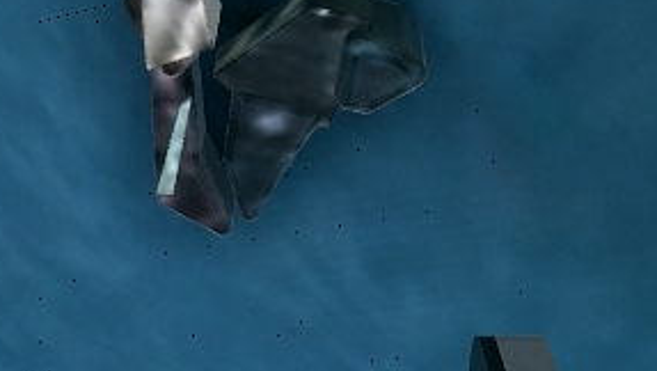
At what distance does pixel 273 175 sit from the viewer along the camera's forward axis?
229mm

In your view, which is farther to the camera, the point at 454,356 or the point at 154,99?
the point at 454,356

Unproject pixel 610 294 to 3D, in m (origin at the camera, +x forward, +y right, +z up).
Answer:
(0.257, 0.052, -0.020)

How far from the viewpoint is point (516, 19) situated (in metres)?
0.23

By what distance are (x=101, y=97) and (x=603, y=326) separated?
4.06 inches

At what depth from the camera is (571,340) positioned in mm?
261

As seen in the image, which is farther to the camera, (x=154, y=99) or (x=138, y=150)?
(x=138, y=150)

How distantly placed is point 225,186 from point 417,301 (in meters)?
0.04

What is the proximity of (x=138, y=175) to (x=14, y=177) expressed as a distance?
0.074 feet

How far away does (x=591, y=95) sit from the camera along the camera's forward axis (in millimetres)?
239

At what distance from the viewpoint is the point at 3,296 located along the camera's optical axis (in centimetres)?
25.6

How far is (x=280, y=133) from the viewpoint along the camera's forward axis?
0.23 metres

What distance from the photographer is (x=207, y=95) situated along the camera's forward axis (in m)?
0.24

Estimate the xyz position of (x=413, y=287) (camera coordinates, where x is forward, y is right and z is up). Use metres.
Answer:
(0.256, 0.016, -0.019)

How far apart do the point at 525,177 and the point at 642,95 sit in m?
0.03

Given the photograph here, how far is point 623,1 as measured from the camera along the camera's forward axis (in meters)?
0.23
